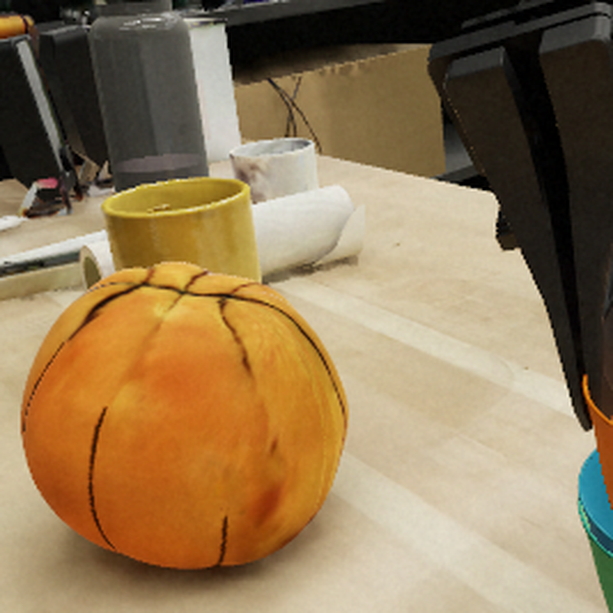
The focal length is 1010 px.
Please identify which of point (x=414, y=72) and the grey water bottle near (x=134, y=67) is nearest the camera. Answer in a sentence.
The grey water bottle near (x=134, y=67) is closer.
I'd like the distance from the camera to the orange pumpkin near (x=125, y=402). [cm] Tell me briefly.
Around 37.5 centimetres.
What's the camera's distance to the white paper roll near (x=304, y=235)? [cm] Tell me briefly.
77.2 centimetres or so.
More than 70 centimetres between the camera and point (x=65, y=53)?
yes
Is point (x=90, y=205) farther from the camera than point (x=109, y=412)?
yes
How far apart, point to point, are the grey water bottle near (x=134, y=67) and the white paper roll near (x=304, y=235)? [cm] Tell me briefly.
Best guess: 27.5 centimetres.
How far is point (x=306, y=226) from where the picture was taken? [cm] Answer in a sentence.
It's about 77.3 centimetres away.
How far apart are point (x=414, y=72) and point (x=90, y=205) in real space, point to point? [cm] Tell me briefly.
approx 118.8 centimetres
